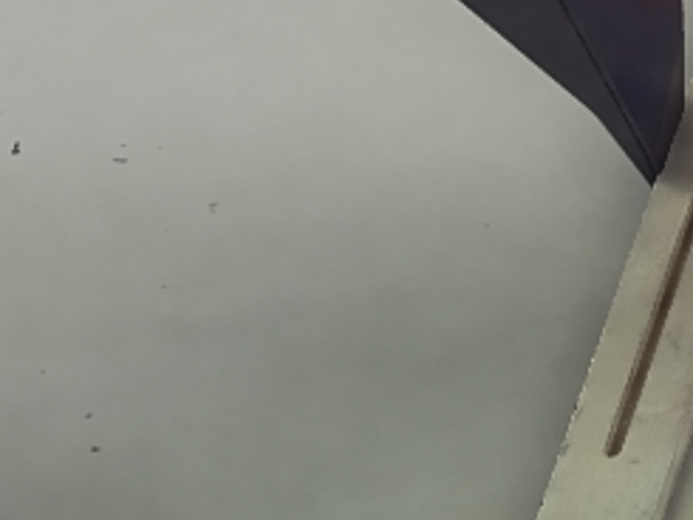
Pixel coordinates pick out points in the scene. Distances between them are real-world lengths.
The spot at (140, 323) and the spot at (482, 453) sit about 6.9 cm from each other.
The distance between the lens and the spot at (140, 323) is 114.7 cm.
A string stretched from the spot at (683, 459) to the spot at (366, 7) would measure 12.6 cm.
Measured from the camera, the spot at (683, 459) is 110.1 cm away.
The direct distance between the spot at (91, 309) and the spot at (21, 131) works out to 4.6 cm.
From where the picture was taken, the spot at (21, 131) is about 118.2 cm away.
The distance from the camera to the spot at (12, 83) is 119.1 cm.
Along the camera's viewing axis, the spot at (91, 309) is 115.1 cm out.
